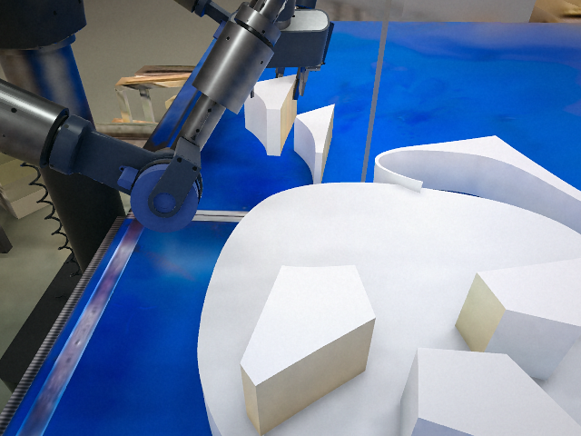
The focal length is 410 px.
Give me the range from the camera to the white tapered block near (311, 142). Reply in plain English.

As far as I can tell, the white tapered block near (311, 142) is 43.2 inches from the camera.

Figure out whether the flat metal strip near (109, 277) or the spot at (221, 422) is nearer the camera. Reply in plain English.

Of the spot at (221, 422) and the flat metal strip near (109, 277), the lower depth value goes to the spot at (221, 422).

closest to cam between the spot at (401, 27) and the thin grey strip near (383, 42)? Reply in plain English.

The nearer to the camera, of the spot at (401, 27) and the thin grey strip near (383, 42), is the thin grey strip near (383, 42).

